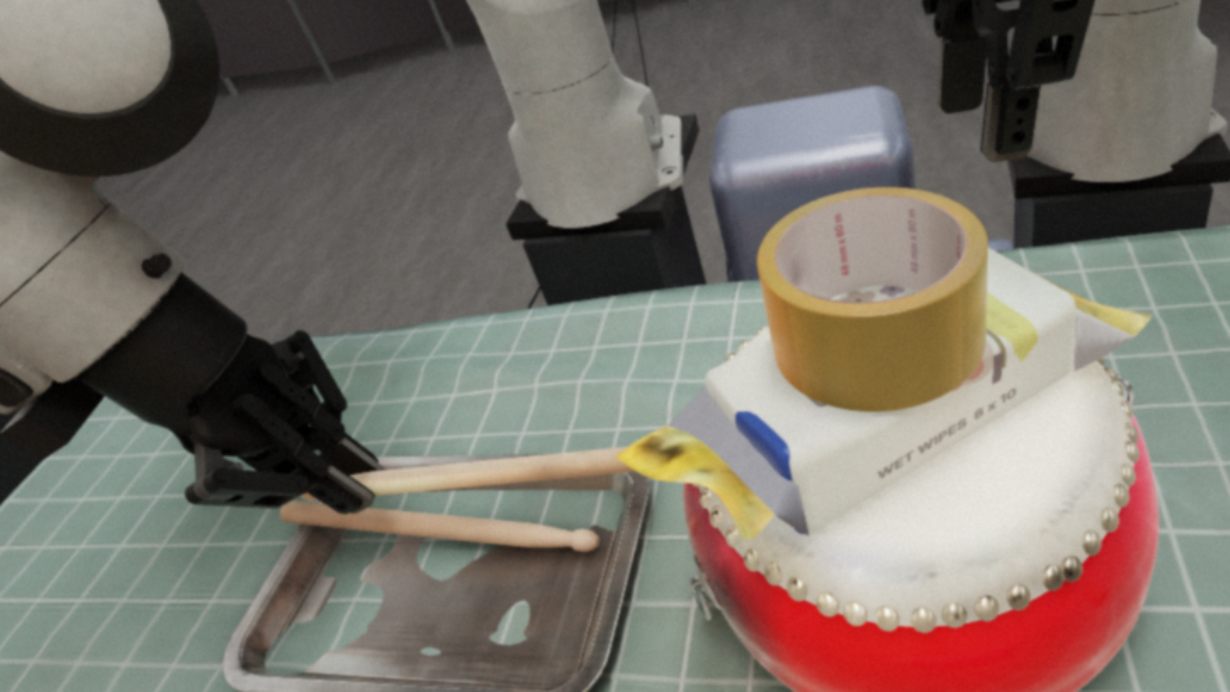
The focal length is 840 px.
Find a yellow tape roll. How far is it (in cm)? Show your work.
Location: (928, 360)
Endpoints: (763, 299), (987, 299)
Size in the image = 987 - 763 = 224 px
Real size: about 9.1 cm
Depth = focal length * real size / size in the image = 840 * 9.1 / 224 = 34.1 cm
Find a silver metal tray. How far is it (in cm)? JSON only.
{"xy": [509, 681], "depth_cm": 49.2}
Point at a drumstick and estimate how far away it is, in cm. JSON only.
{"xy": [455, 523], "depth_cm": 56.6}
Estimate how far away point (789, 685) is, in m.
0.419
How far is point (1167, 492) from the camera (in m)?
0.492
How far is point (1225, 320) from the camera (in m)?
0.583
